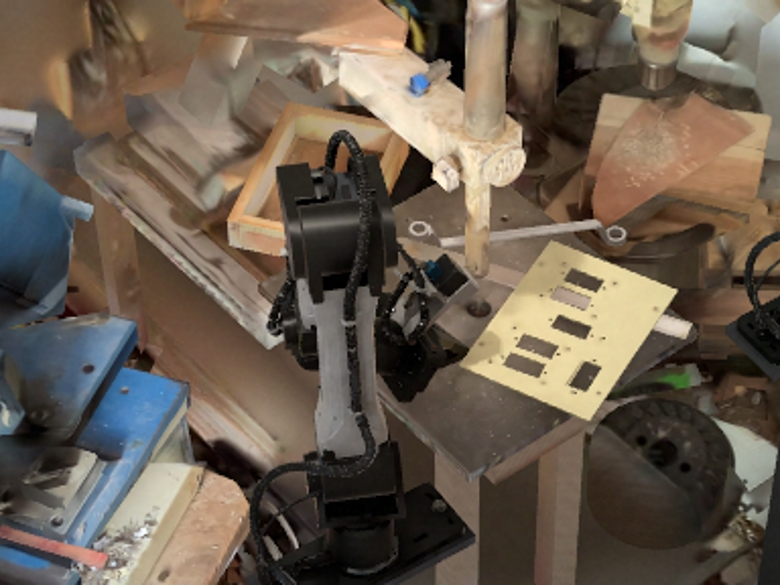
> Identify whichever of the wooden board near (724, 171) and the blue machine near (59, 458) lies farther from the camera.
the wooden board
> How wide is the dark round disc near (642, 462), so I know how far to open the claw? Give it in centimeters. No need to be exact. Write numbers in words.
seventeen centimetres
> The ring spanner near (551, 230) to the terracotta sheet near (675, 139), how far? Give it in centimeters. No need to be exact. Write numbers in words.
thirty-three centimetres
